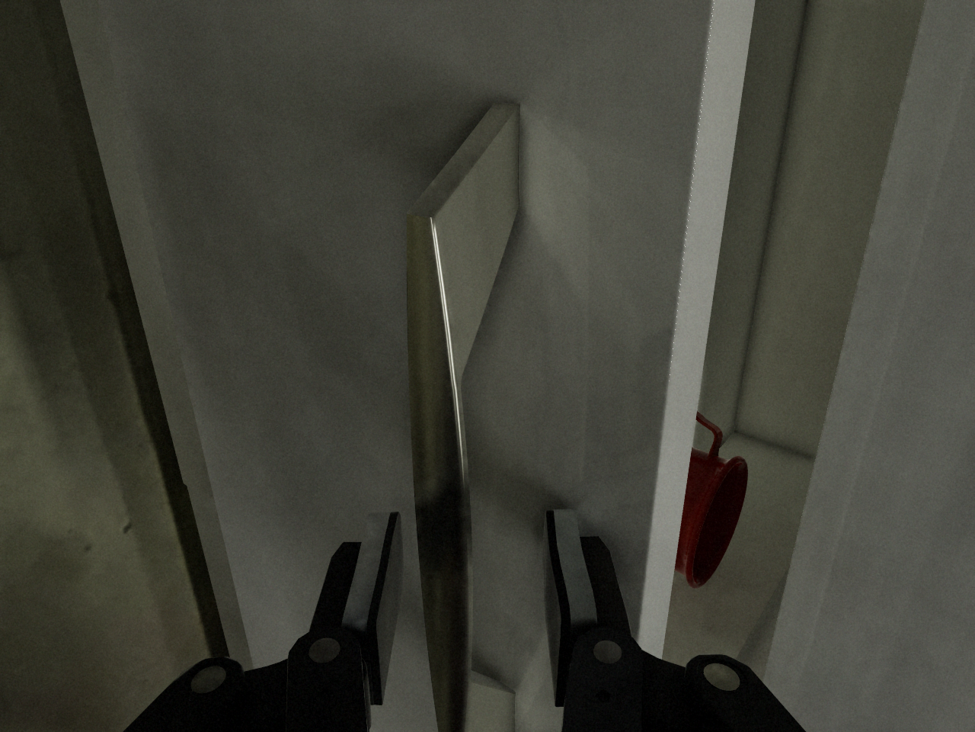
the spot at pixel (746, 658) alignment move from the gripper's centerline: right by 193 millimeters / down by 308 millimeters
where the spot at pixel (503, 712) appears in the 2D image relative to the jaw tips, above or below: below
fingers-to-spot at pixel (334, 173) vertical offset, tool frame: up by 76 millimeters
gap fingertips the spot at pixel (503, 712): 71 millimeters
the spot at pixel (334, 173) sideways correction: left by 34 millimeters
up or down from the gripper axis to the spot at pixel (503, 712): down
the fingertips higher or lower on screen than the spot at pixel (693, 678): higher
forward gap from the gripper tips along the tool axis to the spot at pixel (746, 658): 242 millimeters
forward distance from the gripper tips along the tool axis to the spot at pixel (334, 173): 43 millimeters
